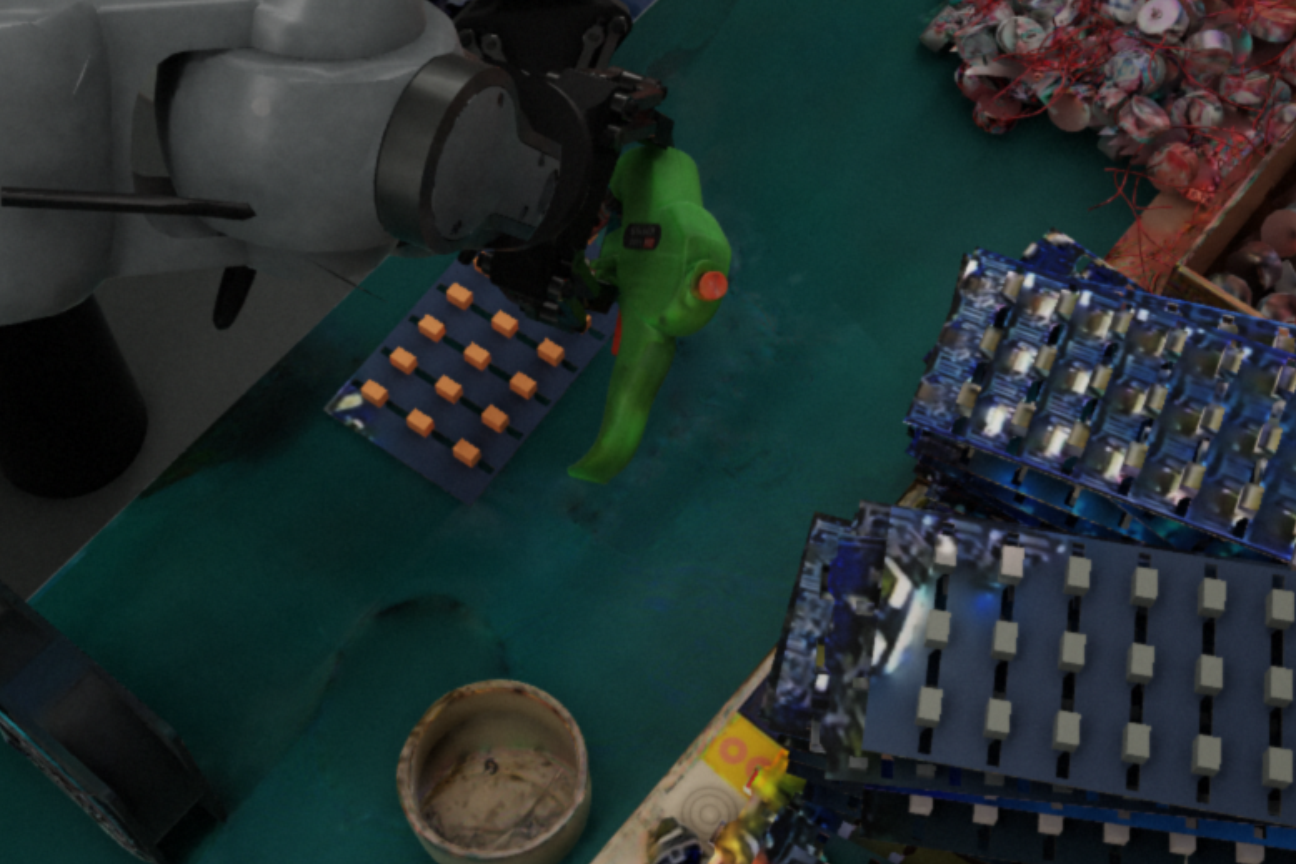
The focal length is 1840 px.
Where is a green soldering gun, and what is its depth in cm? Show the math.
Position in the image: (657, 263)
Edge pixels: (644, 432), (666, 150)
Size in pixels = √((666 − 644)² + (432 − 150)²) = 283 px
Real size ≈ 12.6 cm
Depth = focal length × real size / size in pixels = 1840 × 12.6 / 283 = 81.9 cm
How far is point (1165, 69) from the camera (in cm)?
97.1
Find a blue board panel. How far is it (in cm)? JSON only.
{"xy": [1191, 412], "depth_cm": 78.0}
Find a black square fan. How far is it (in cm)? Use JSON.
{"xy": [100, 768], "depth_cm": 76.2}
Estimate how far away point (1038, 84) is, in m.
0.995
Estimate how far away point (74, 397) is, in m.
1.381
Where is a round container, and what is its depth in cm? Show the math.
Position in the image: (505, 796)
Edge pixels: (410, 825), (582, 739)
Size in pixels = √((582 − 410)² + (825 − 739)²) = 192 px
Real size ≈ 8.5 cm
Depth = focal length × real size / size in pixels = 1840 × 8.5 / 192 = 81.5 cm
